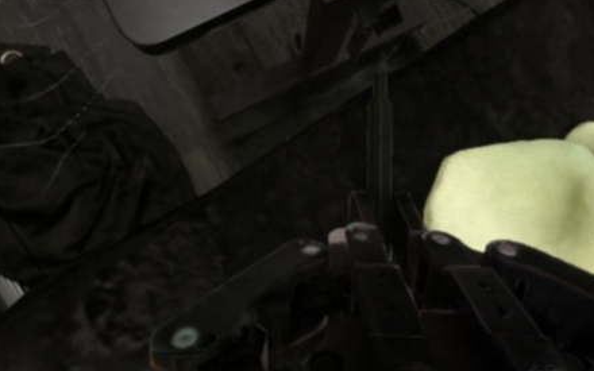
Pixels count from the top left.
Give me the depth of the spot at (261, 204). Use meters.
0.251 m.
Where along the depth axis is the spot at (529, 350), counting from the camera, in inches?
3.1 in.
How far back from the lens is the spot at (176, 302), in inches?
9.7 in.
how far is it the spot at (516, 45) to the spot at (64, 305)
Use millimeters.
322 mm.
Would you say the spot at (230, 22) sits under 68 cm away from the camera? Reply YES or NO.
YES.
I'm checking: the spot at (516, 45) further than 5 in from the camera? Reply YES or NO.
YES.
